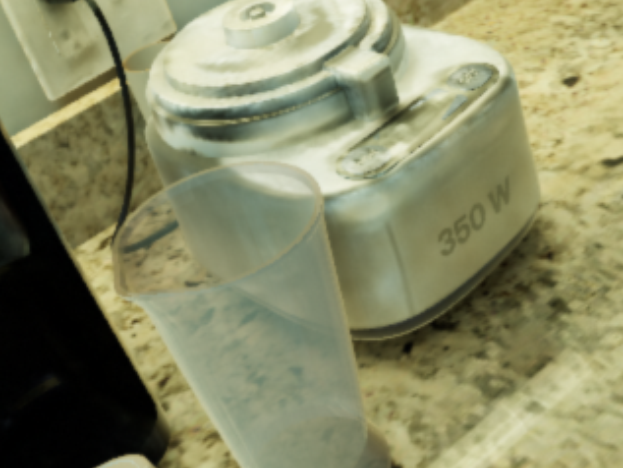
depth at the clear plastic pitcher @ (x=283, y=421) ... 20.2 inches.
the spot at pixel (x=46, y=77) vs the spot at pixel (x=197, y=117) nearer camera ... The spot at pixel (x=197, y=117).
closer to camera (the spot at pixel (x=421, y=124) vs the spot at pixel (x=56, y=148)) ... The spot at pixel (x=421, y=124).
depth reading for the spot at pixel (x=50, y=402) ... 26.4 inches.
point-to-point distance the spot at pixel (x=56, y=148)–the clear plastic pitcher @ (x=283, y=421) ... 15.6 inches.
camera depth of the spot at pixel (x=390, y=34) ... 26.7 inches.
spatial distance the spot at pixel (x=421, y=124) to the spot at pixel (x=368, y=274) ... 3.7 inches.
